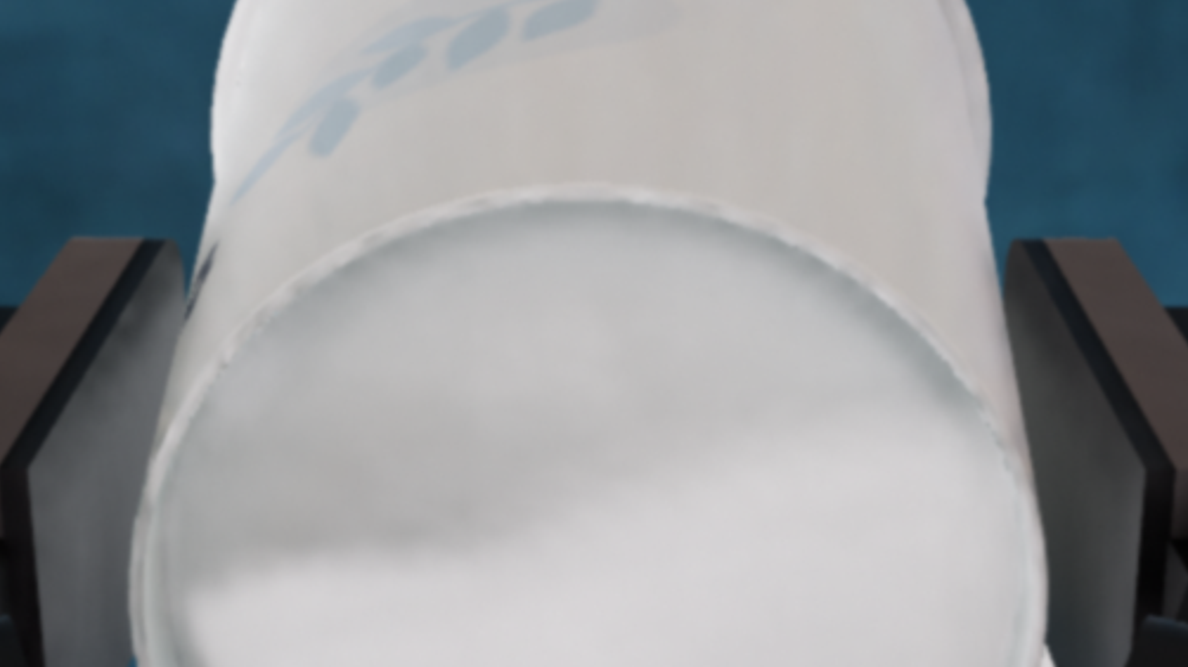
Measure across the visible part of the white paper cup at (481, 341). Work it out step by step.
Real span ≈ 5.0 cm
Edge pixels: (170, 374), (998, 287)
Span in the image = √((998 − 170)² + (374 − 287)²) = 833 px
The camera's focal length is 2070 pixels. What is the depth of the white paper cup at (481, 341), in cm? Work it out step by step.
Distance from the camera = focal length × real span / span in the image = 2070 × 5.0 / 833 = 12.4 cm
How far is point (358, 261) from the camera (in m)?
0.118
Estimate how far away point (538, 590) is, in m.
0.123
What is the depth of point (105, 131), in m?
0.288
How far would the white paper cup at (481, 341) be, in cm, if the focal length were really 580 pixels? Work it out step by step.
Distance from the camera = focal length × real span / span in the image = 580 × 5.0 / 833 = 3.5 cm
